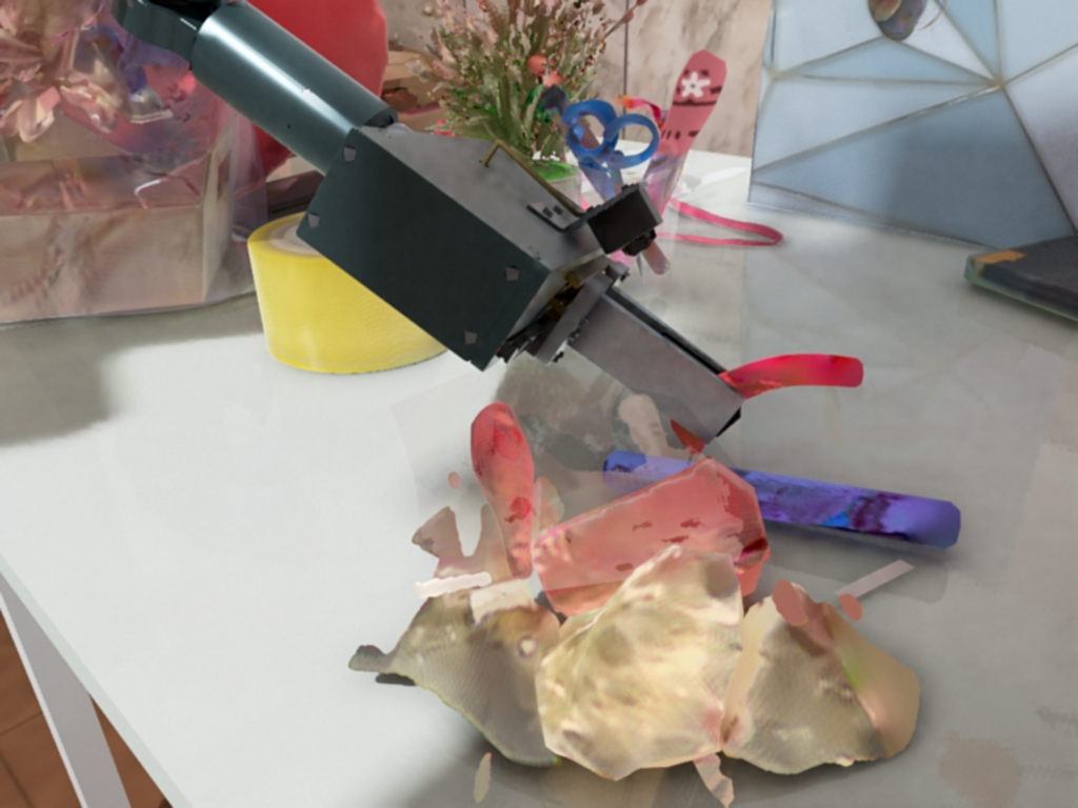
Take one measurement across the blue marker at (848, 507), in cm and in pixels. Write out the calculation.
Physical size ~ 1.7 cm
Edges: (844, 532), (852, 486)
Apparent size = sqrt((852 - 844)**2 + (532 - 486)**2) = 47 px
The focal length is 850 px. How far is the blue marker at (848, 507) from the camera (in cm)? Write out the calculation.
Distance from the camera = focal length * physical size / apparent size = 850 * 1.7 / 47 = 30.7 cm
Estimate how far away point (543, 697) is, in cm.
22.7
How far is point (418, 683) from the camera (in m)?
0.247
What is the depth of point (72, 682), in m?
0.917
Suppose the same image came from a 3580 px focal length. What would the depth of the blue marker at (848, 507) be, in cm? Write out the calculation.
Distance from the camera = focal length * physical size / apparent size = 3580 * 1.7 / 47 = 129.5 cm
